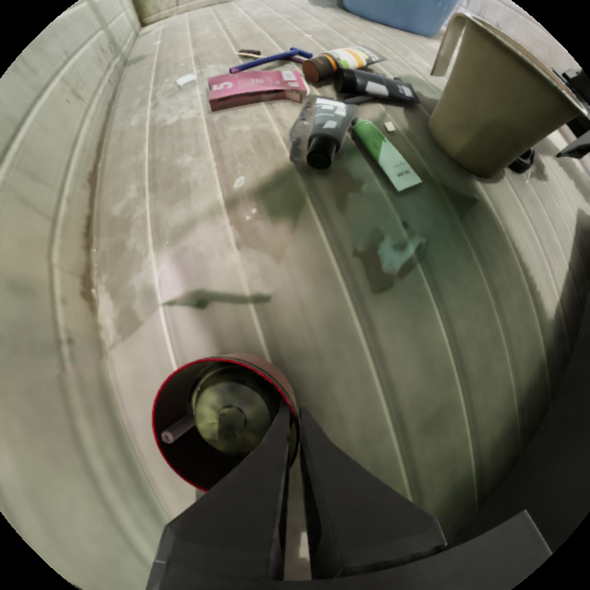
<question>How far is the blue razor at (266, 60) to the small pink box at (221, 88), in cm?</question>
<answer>8.0 cm</answer>
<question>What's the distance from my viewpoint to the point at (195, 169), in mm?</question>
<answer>189 mm</answer>
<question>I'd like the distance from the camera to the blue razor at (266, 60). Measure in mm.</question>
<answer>211 mm</answer>
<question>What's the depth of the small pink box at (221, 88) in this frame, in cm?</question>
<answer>19.5 cm</answer>
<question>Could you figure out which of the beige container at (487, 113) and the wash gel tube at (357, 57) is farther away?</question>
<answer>the wash gel tube</answer>
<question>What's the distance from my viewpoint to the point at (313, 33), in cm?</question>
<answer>26.8 cm</answer>
